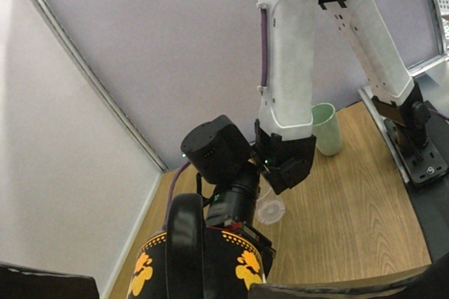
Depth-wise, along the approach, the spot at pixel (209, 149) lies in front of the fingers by 8.7 inches.
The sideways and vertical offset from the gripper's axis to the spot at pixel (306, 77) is 5.3 inches right and 2.4 inches up.
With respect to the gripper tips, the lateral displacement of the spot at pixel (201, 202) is 0.4 inches right.
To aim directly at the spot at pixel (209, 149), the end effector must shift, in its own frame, down.
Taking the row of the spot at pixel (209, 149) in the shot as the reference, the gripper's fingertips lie below it.
